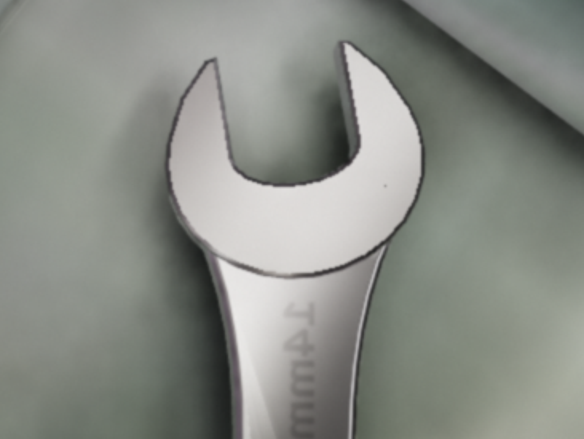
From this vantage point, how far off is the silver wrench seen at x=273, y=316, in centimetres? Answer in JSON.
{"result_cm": 13.6}

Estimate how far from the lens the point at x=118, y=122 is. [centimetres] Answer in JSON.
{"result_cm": 15.6}

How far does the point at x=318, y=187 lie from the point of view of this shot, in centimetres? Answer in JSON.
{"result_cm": 13.7}

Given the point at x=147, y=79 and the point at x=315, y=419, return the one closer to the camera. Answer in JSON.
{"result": "point at x=315, y=419"}

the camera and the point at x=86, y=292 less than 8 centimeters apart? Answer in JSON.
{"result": false}

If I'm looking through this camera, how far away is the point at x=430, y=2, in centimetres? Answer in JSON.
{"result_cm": 15.0}

